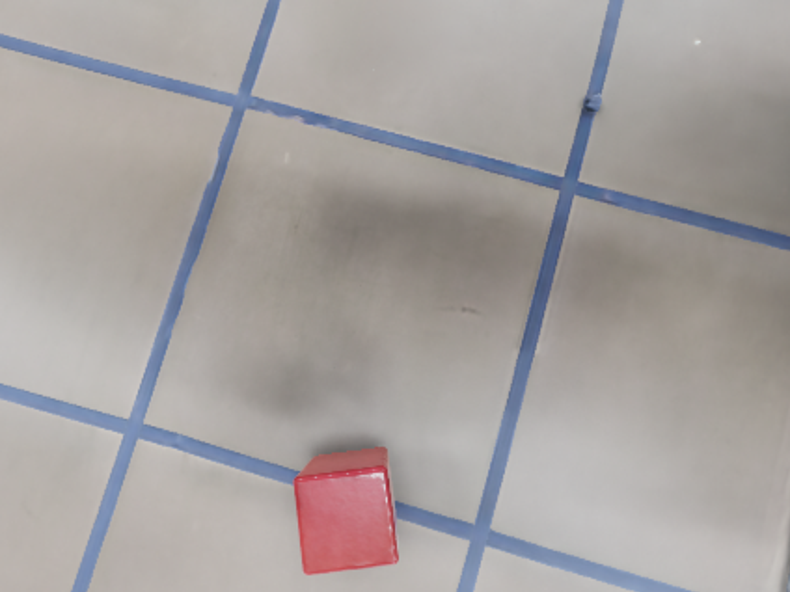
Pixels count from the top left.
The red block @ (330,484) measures 50 mm across.
